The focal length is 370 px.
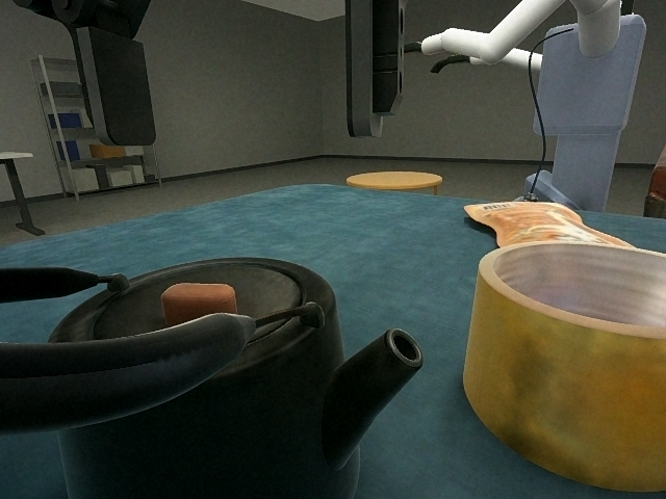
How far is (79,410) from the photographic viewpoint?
36 mm

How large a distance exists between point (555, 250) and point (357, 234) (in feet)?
0.788

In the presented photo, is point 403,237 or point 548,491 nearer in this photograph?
point 548,491

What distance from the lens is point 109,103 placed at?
0.424 ft

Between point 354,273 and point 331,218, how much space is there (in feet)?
0.597

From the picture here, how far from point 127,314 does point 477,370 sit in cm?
13.0

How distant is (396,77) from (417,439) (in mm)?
128

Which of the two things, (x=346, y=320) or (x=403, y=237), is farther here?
(x=403, y=237)

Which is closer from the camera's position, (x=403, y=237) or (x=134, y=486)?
(x=134, y=486)

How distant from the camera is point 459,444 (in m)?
0.141

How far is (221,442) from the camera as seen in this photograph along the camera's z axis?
0.263 ft

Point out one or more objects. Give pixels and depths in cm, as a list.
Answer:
- black kettle (189,378): 4.6 cm

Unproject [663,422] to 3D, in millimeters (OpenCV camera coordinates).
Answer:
(98, 51, 111)

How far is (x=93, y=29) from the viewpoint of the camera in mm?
122

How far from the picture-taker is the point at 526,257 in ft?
0.581

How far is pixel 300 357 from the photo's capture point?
8.9 centimetres

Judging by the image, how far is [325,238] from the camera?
39.4 cm

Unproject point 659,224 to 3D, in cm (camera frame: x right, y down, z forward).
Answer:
(34.9, -2.7, 39.9)
